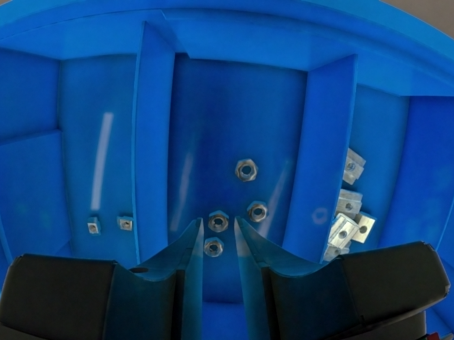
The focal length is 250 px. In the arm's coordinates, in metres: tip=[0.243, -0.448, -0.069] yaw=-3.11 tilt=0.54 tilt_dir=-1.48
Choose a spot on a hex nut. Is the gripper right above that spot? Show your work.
Hex nut: pixel (241, 164)
Going straight down, the gripper lands at: (219, 203)
Error right in the picture ≈ 0.014 m
Error up in the picture ≈ 0.026 m
Picture right, in the arm's axes = (cos(yaw), sin(yaw)) = (cos(-3.11), sin(-3.11)) = (-1.000, -0.032)
Picture up, in the arm's axes = (-sin(yaw), cos(yaw)) = (0.032, -1.000)
Move = error right × picture right + error up × picture up = 0.014 × (-1.000, -0.032) + 0.026 × (0.032, -1.000) = (-0.013, -0.026) m
Target = tip + move = (0.243, -0.448) + (-0.013, -0.026) = (0.230, -0.474) m
Length of the move = √((-0.013)² + (-0.026)²) = 0.029 m
Lined up (within 0.02 m)? 0.029 ≥ 0.02, so no
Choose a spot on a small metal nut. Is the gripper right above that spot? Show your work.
Small metal nut: pixel (225, 216)
Going straight down, the gripper lands at: (219, 203)
Error right in the picture ≈ 0.004 m
Error up in the picture ≈ -0.007 m
Picture right, in the arm's axes = (cos(yaw), sin(yaw)) = (cos(-3.11), sin(-3.11)) = (-1.000, -0.032)
Picture up, in the arm's axes = (-sin(yaw), cos(yaw)) = (0.032, -1.000)
Move = error right × picture right + error up × picture up = 0.004 × (-1.000, -0.032) + (-0.007) × (0.032, -1.000) = (-0.004, 0.007) m
Target = tip + move = (0.243, -0.448) + (-0.004, 0.007) = (0.239, -0.441) m
Length of the move = √((-0.004)² + 0.007²) = 0.008 m
Lined up (within 0.02 m)? 0.008 < 0.02, so yes
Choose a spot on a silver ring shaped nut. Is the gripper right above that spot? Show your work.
Silver ring shaped nut: pixel (263, 217)
Going straight down, the gripper lands at: (219, 203)
Error right in the picture ≈ 0.028 m
Error up in the picture ≈ -0.009 m
Picture right, in the arm's axes = (cos(yaw), sin(yaw)) = (cos(-3.11), sin(-3.11)) = (-1.000, -0.032)
Picture up, in the arm's axes = (-sin(yaw), cos(yaw)) = (0.032, -1.000)
Move = error right × picture right + error up × picture up = 0.028 × (-1.000, -0.032) + (-0.009) × (0.032, -1.000) = (-0.028, 0.008) m
Target = tip + move = (0.243, -0.448) + (-0.028, 0.008) = (0.215, -0.440) m
Length of the move = √((-0.028)² + 0.008²) = 0.029 m
Lined up (within 0.02 m)? 0.029 ≥ 0.02, so no
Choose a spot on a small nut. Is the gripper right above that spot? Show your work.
Small nut: pixel (94, 222)
Going straight down, the gripper lands at: (219, 203)
Error right in the picture ≈ -0.088 m
Error up in the picture ≈ -0.012 m
Picture right, in the arm's axes = (cos(yaw), sin(yaw)) = (cos(-3.11), sin(-3.11)) = (-1.000, -0.032)
Picture up, in the arm's axes = (-sin(yaw), cos(yaw)) = (0.032, -1.000)
Move = error right × picture right + error up × picture up = -0.088 × (-1.000, -0.032) + (-0.012) × (0.032, -1.000) = (0.088, 0.015) m
Target = tip + move = (0.243, -0.448) + (0.088, 0.015) = (0.331, -0.433) m
Length of the move = √(0.088² + 0.015²) = 0.089 m
Lined up (within 0.02 m)? 0.089 ≥ 0.02, so no
